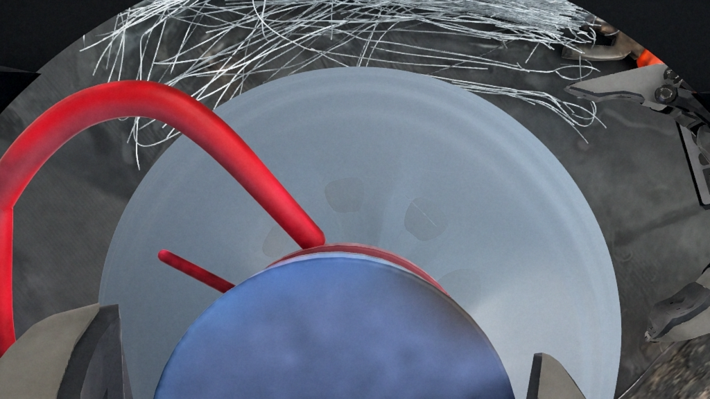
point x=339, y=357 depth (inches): 4.9
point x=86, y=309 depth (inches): 4.2
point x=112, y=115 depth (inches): 6.5
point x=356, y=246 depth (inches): 6.9
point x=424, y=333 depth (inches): 4.9
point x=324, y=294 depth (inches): 4.9
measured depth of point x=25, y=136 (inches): 6.5
